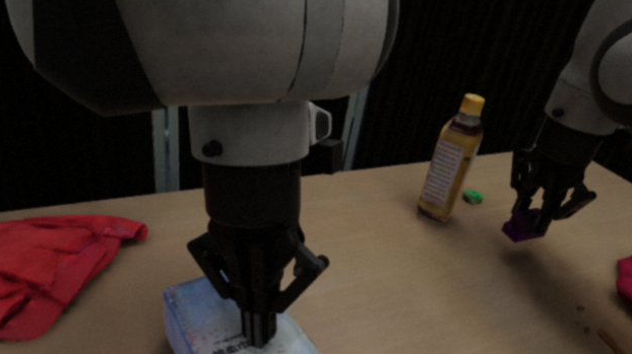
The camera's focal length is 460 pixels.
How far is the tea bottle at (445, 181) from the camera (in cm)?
73.5
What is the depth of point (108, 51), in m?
0.176
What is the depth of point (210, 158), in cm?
31.8
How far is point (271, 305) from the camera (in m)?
0.384
